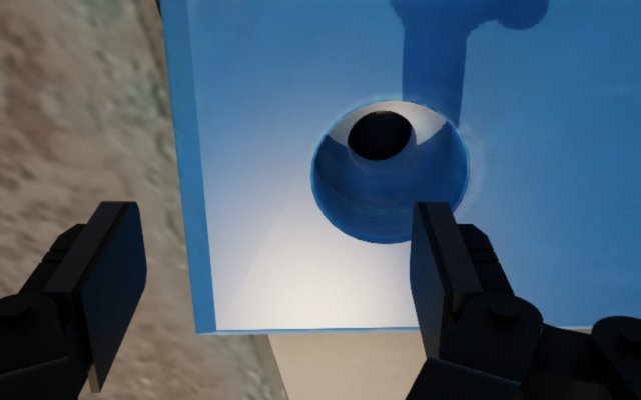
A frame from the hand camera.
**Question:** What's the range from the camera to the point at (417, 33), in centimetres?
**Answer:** It's 15.1 centimetres away.

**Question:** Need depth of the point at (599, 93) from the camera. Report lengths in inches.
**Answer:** It's 6.2 inches away.

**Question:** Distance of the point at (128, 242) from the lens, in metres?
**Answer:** That's 0.140 metres.

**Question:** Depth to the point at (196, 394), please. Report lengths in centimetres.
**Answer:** That's 27.1 centimetres.

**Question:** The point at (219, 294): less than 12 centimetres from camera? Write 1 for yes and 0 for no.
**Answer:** 0

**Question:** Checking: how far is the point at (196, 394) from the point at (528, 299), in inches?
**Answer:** About 5.7 inches, straight-line.

